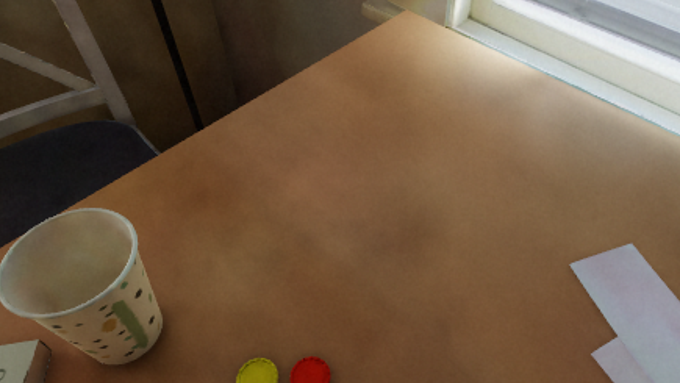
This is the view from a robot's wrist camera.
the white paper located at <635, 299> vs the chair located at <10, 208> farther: The chair.
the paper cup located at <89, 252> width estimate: 0.121 meters.
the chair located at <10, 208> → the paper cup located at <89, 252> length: 0.573 meters.
